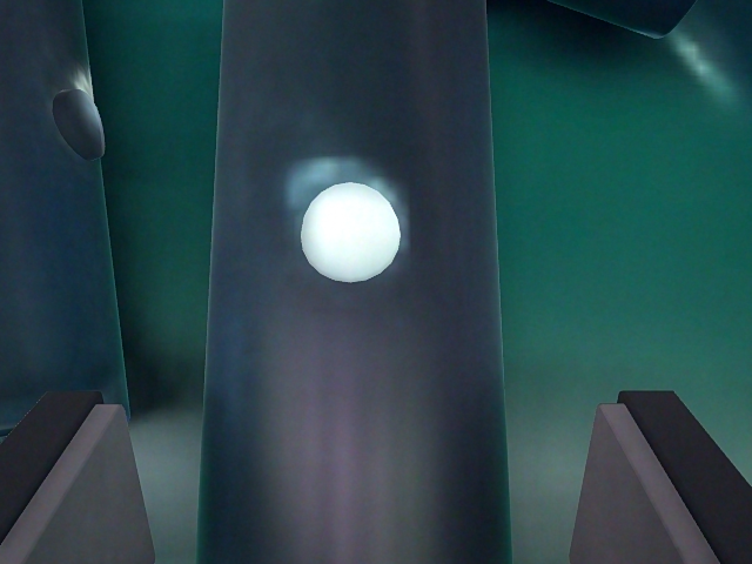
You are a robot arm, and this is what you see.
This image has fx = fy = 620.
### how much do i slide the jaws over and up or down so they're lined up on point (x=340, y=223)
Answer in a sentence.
Move the gripper 3 millimeters left and 31 millimeters up.

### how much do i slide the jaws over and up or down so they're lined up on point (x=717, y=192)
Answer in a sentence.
Move the gripper 80 millimeters right and 16 millimeters up.

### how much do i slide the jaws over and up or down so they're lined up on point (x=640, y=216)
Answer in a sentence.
Move the gripper 62 millimeters right and 12 millimeters up.

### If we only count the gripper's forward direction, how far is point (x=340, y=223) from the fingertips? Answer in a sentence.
Point (x=340, y=223) is 13 millimeters ahead.

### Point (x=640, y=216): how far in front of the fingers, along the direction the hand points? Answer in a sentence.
I'd say 71 millimeters.

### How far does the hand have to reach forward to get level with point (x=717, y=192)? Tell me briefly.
About 75 millimeters along the axis.

